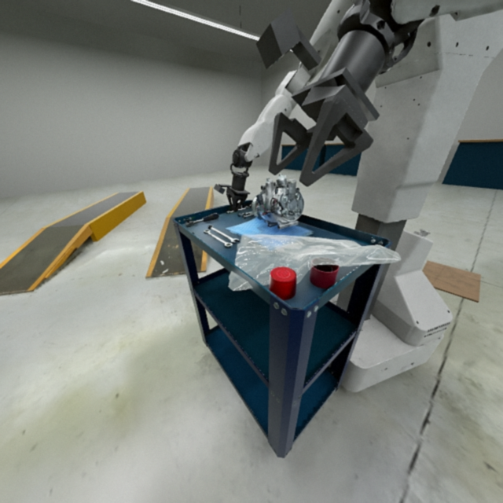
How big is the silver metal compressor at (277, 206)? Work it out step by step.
Physical size ≈ 16.8 cm
Opposite edges: (269, 226), (288, 180)
Apparent size = √((288 - 269)² + (226 - 180)²) = 50 px
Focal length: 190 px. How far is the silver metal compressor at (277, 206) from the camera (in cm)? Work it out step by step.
Distance = focal length · physical size / apparent size = 190 · 16.8 / 50 = 63.8 cm
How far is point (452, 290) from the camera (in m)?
1.46
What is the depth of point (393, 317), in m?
0.87
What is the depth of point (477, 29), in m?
0.43
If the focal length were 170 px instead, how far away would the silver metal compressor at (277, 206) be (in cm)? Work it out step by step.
Distance = focal length · physical size / apparent size = 170 · 16.8 / 50 = 57.1 cm
